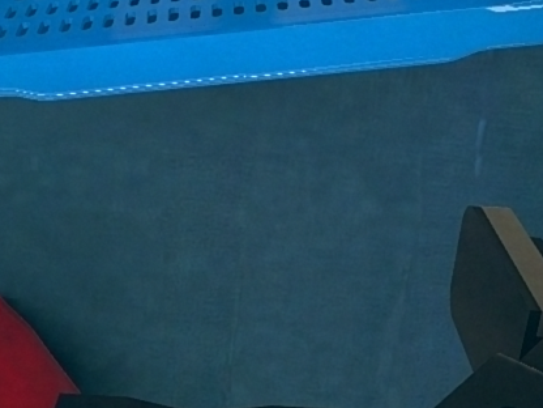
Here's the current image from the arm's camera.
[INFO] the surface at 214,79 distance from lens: 28.6 cm
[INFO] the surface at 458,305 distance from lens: 15.1 cm
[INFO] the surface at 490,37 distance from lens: 28.2 cm
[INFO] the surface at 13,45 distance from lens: 28.5 cm
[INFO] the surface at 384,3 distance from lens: 28.7 cm
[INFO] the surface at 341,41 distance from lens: 28.1 cm
